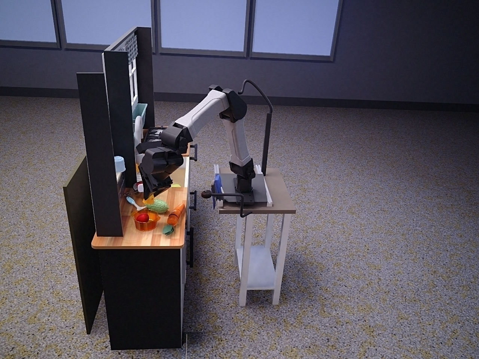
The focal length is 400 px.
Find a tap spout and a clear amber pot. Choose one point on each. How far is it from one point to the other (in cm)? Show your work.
Tap spout: pixel (137, 126), depth ≈ 163.7 cm
Clear amber pot: pixel (153, 215), depth ≈ 137.4 cm
Offset across the image ≈ 36.3 cm
Depth offset = 163.7 − 137.4 = 26.3 cm
Distance = √(offset across the image² + depth offset²) = √(36.3² + 26.3²) = 44.8 cm
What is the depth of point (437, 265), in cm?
211.2
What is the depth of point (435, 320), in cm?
176.3
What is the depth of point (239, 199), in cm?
150.9
